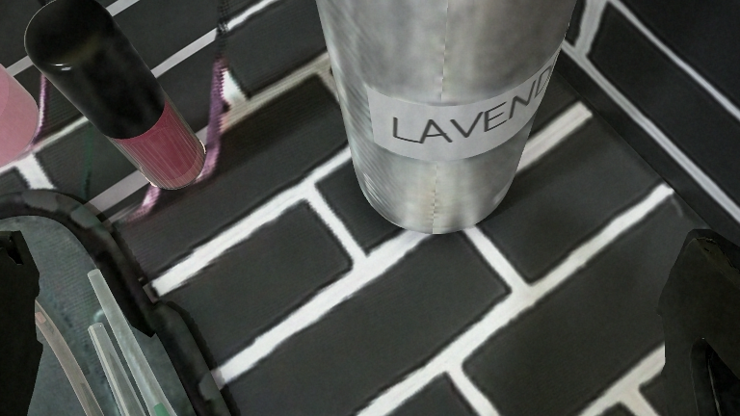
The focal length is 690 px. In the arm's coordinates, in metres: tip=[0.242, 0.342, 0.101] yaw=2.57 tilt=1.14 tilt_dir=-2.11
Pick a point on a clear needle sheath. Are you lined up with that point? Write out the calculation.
Clear needle sheath: at (123, 401)
Where the gripper would land if lowered vertically: (394, 382)
Gap right in the picture ≈ -0.090 m
Gap up in the picture ≈ -0.006 m
Picture right, in the arm's axes = (cos(yaw), sin(yaw)) = (cos(2.57), sin(2.57)) = (-0.841, 0.541)
Picture up, in the arm's axes = (-sin(yaw), cos(yaw)) = (-0.541, -0.841)
Move = gap right × picture right + gap up × picture up = -0.090 × (-0.841, 0.541) + (-0.006) × (-0.541, -0.841) = (0.079, -0.044) m
Goal = tip + move = (0.242, 0.342) + (0.079, -0.044) = (0.321, 0.298) m
Distance to move = √(0.079² + (-0.044)²) = 0.090 m
Lined up (within 0.02 m)? 0.090 ≥ 0.02, so no
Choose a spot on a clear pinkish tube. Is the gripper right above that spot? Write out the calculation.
Clear pinkish tube: at (74, 368)
Where the gripper would land if lowered vertically: (394, 382)
Gap right in the picture ≈ -0.110 m
Gap up in the picture ≈ 0.005 m
Picture right, in the arm's axes = (cos(yaw), sin(yaw)) = (cos(2.57), sin(2.57)) = (-0.841, 0.541)
Picture up, in the arm's axes = (-sin(yaw), cos(yaw)) = (-0.541, -0.841)
Move = gap right × picture right + gap up × picture up = -0.110 × (-0.841, 0.541) + 0.005 × (-0.541, -0.841) = (0.090, -0.064) m
Goal = tip + move = (0.242, 0.342) + (0.090, -0.064) = (0.332, 0.278) m
Distance to move = √(0.090² + (-0.064)²) = 0.110 m
Lined up (within 0.02 m)? 0.110 ≥ 0.02, so no
